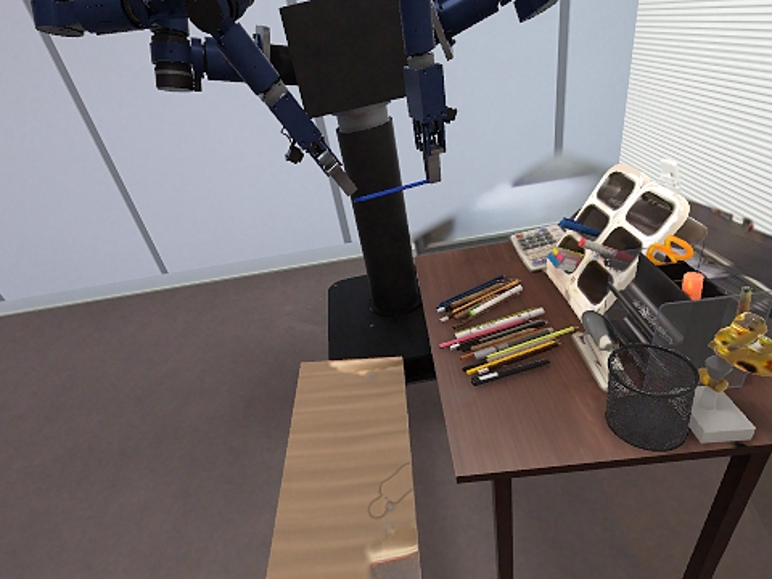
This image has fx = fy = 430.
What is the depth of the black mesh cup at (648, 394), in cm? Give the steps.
Real size ≈ 12.6 cm
Opposite edges: (637, 446), (659, 345)
Apparent size = √((659 − 637)² + (446 − 345)²) = 103 px
Depth = focal length × real size / apparent size = 430 × 12.6 / 103 = 52.6 cm
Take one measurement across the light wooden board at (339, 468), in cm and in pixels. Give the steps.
Real size ≈ 27.2 cm
Opposite edges: (284, 468), (411, 468)
Apparent size = 411 − 284 = 127 px
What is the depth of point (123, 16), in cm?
67.4
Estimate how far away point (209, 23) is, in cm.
61.0
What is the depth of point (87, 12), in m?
0.692
